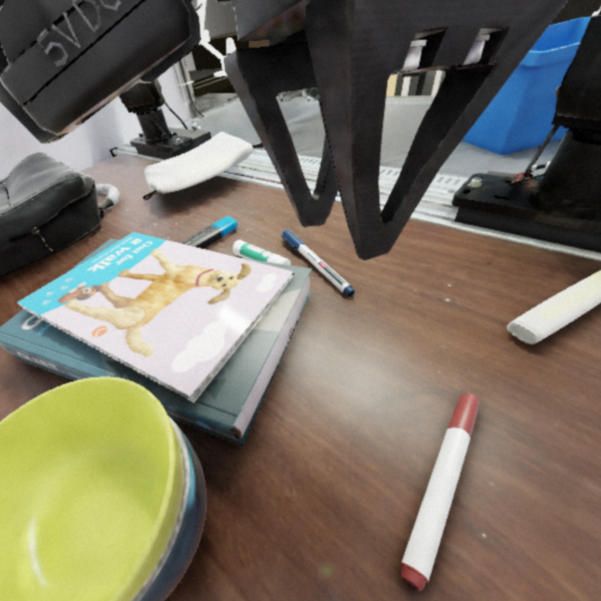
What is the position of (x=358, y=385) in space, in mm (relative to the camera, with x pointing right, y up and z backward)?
(42, -72, -229)

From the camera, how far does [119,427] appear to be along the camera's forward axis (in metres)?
0.153

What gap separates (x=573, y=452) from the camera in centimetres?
19.1

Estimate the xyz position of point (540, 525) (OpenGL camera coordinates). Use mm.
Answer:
(128, -126, -162)

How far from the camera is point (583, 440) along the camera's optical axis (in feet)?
0.646

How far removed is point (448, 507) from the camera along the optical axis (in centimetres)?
15.9

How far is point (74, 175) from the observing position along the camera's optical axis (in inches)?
15.94

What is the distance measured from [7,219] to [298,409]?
44.9 centimetres

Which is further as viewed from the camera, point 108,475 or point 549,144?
point 549,144

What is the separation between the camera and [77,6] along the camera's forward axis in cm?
6.3

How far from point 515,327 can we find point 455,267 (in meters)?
0.093

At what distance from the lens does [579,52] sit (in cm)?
27.6

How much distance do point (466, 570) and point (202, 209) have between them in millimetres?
519

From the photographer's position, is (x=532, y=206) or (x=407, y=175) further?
(x=532, y=206)

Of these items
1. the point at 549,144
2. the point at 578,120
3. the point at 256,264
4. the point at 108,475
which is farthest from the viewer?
the point at 549,144

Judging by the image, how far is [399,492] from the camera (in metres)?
0.172

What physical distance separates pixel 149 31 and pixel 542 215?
15.26 inches
